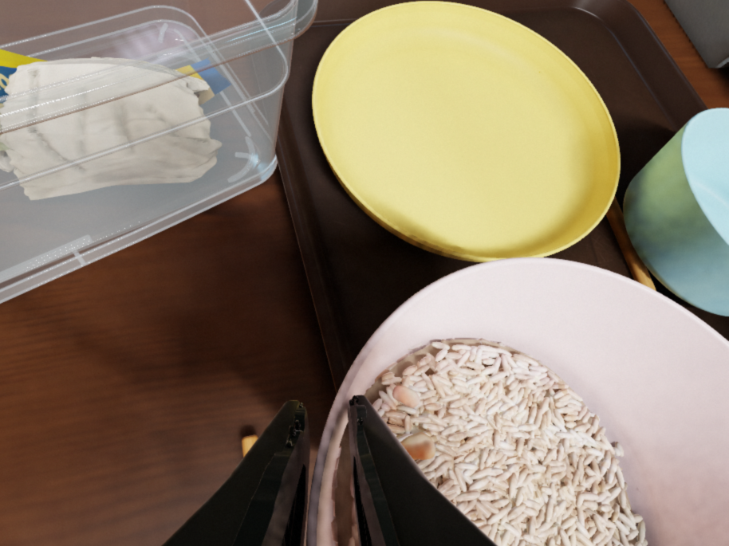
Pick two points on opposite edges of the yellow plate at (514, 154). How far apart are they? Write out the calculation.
Physical size: about 18.8 cm
Edges: (320, 61), (610, 206)
Size in pixels = sqrt((610 - 320)^2 + (206 - 61)^2) = 324 px
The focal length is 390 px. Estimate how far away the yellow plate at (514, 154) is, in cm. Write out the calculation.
Distance = focal length * physical size / size in pixels = 390 * 18.8 / 324 = 22.6 cm
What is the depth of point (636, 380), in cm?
11.5
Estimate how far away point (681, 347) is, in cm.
10.3
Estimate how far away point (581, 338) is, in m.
0.12
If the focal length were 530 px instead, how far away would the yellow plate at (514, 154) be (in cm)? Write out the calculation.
Distance = focal length * physical size / size in pixels = 530 * 18.8 / 324 = 30.8 cm
